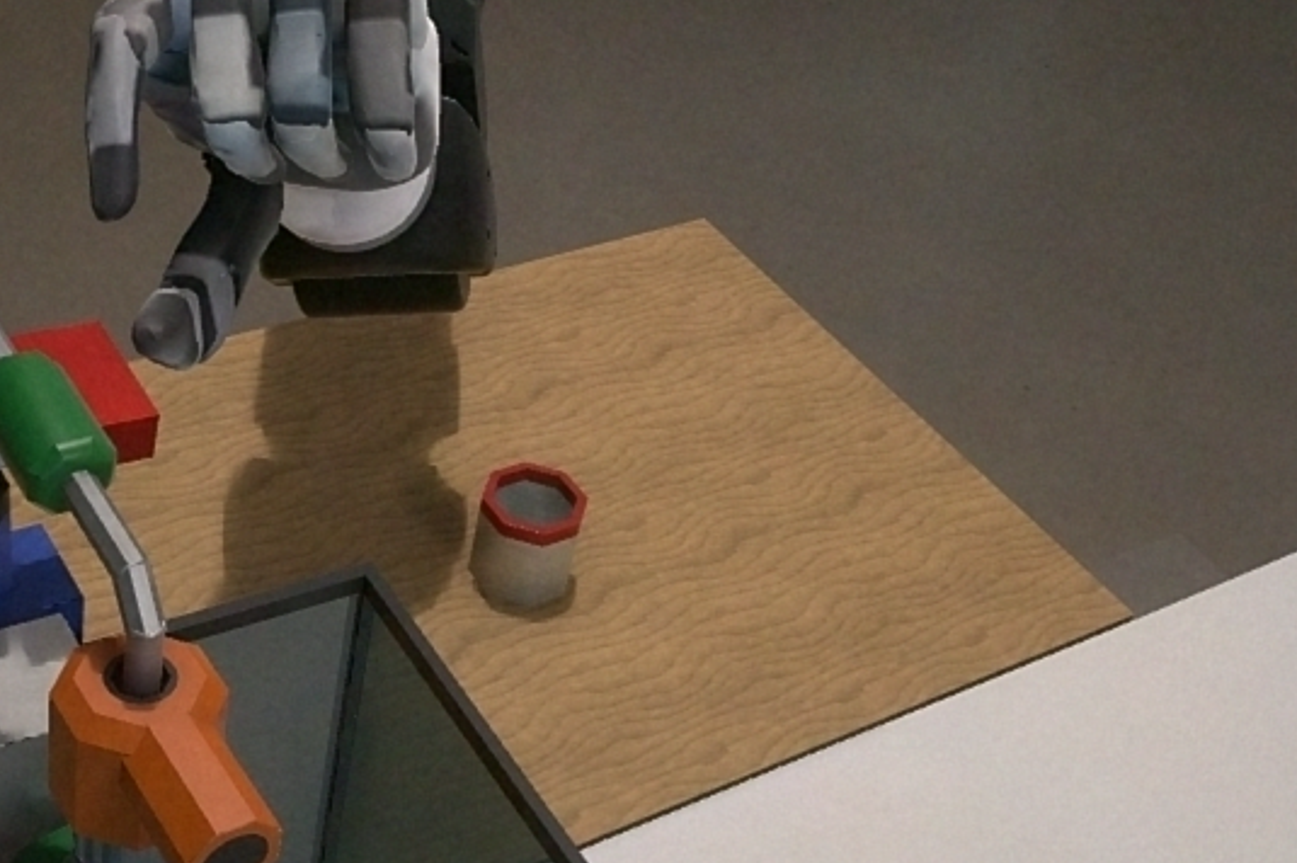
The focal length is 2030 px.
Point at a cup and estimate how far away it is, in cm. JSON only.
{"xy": [536, 544], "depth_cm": 71.1}
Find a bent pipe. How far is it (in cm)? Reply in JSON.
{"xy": [52, 442], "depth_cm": 37.9}
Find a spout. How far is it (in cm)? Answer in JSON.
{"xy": [100, 789], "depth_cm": 37.8}
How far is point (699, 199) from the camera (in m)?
2.348
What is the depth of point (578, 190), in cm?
232.6
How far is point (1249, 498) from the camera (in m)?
2.085
